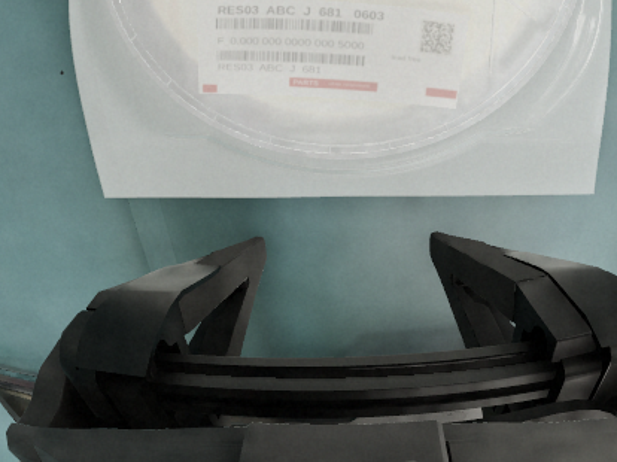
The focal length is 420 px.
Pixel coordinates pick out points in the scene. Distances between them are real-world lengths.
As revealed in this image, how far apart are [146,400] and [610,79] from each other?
0.199 m

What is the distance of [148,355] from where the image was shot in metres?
0.079

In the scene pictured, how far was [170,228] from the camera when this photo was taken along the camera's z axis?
0.194m

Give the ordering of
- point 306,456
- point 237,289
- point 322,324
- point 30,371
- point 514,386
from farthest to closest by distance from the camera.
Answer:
point 30,371, point 322,324, point 237,289, point 514,386, point 306,456

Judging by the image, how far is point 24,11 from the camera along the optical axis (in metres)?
0.139

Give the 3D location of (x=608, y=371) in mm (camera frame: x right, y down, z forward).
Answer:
(61, 31, 67)

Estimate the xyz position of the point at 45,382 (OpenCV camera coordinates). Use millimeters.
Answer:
(-62, 36, 82)

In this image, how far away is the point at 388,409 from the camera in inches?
3.21

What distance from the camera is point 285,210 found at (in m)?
0.184

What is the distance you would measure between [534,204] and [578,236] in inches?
1.43

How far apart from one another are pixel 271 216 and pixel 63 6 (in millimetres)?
133

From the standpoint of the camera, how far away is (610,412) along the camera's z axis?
0.220ft

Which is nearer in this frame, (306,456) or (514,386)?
(306,456)

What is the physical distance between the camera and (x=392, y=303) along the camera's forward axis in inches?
8.23

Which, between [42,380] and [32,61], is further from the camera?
[32,61]

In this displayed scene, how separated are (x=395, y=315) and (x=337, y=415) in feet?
0.446

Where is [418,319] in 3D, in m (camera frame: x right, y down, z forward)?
(0.058, 0.048, 0.215)

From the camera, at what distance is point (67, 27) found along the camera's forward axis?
143 millimetres

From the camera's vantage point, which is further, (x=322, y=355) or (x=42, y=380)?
(x=322, y=355)

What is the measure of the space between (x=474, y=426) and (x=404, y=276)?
5.79 inches

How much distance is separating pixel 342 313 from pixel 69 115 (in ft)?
0.545

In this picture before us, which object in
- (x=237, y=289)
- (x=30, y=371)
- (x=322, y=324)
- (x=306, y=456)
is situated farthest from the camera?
(x=30, y=371)

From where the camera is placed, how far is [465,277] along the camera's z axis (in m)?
0.123
